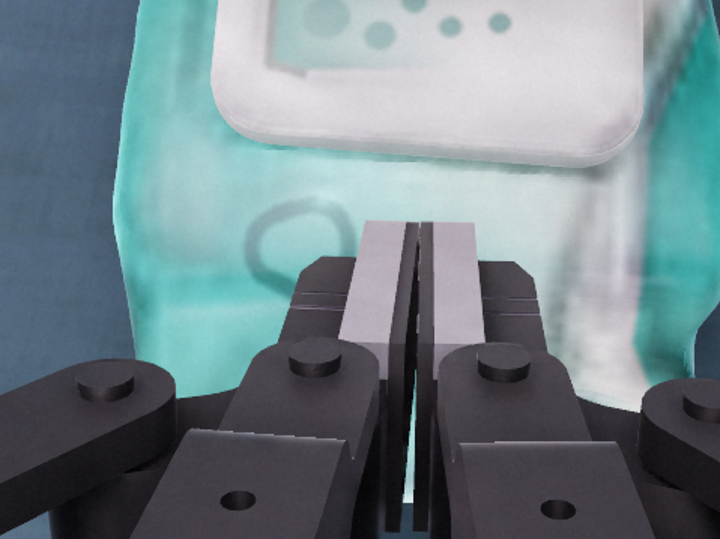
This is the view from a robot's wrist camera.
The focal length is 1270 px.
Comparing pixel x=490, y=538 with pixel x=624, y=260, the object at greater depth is pixel x=624, y=260.
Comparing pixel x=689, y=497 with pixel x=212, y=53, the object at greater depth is pixel x=212, y=53.
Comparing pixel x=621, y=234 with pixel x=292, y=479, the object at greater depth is pixel x=621, y=234.
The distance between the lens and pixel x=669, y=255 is 19 cm.
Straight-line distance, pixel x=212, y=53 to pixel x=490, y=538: 13 cm.
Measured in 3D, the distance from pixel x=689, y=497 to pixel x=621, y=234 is 8 cm.
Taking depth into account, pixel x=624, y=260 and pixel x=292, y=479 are 11 cm apart.
